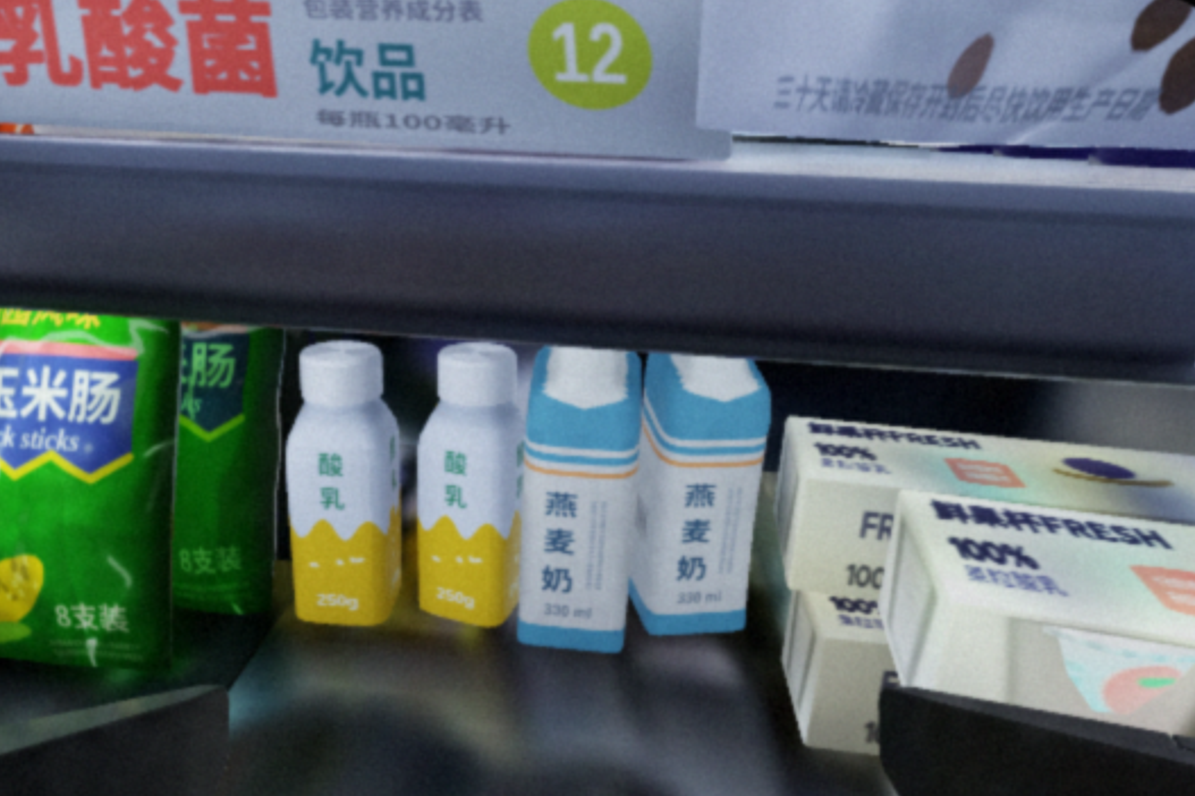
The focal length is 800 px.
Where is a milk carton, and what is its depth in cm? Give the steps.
Position in the image: (568, 436)
Endpoints: (521, 497), (634, 503)
Span in pixels = sqrt((634 - 521)^2 + (503 - 497)^2) = 113 px
Real span: about 5.0 cm
Depth = focal length * real span / span in pixels = 800 * 5.0 / 113 = 35.4 cm
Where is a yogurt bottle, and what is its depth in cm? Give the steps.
Position in the image: (352, 477)
Endpoints: (290, 517), (400, 514)
Span in pixels = sqrt((400 - 290)^2 + (517 - 514)^2) = 110 px
Real span: about 5.3 cm
Depth = focal length * real span / span in pixels = 800 * 5.3 / 110 = 38.5 cm
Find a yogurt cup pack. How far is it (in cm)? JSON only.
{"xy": [853, 470], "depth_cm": 32.6}
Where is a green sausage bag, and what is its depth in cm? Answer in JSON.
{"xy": [14, 438], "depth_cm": 33.2}
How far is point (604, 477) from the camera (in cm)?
34.6
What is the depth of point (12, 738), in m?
0.072
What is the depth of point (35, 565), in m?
0.336
